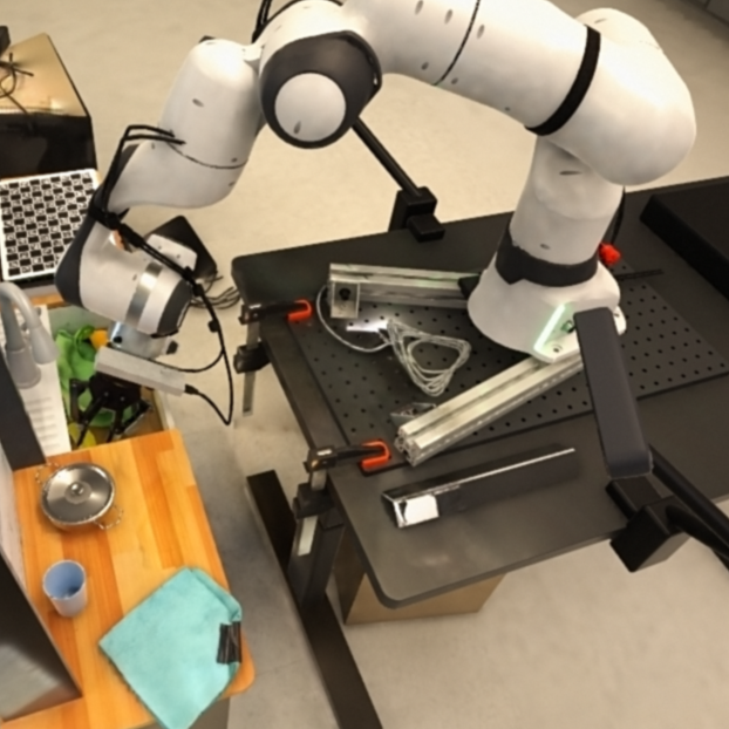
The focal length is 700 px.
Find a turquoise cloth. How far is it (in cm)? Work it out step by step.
Position in the image: (197, 615)
Edge pixels: (134, 693), (237, 602)
Span in pixels = √((237 − 134)² + (693 − 602)²) = 137 px
True span ≈ 15.8 cm
Distance = focal length × true span ÷ span in pixels = 700 × 15.8 ÷ 137 = 80.7 cm
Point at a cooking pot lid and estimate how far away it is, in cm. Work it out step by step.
Position in the image: (77, 494)
Edge pixels: (51, 520), (104, 467)
Span in pixels = √((104 − 51)² + (520 − 467)²) = 75 px
True span ≈ 9.9 cm
Distance = focal length × true span ÷ span in pixels = 700 × 9.9 ÷ 75 = 92.4 cm
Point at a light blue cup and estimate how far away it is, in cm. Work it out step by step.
Position in the image: (62, 583)
Edge pixels: (62, 561), (66, 616)
Span in pixels = √((66 − 62)² + (616 − 561)²) = 55 px
True span ≈ 7.0 cm
Distance = focal length × true span ÷ span in pixels = 700 × 7.0 ÷ 55 = 89.1 cm
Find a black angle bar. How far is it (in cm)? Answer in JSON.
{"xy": [460, 482], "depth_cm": 84.9}
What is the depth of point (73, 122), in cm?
182.3
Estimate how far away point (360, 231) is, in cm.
238.7
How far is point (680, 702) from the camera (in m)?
1.43
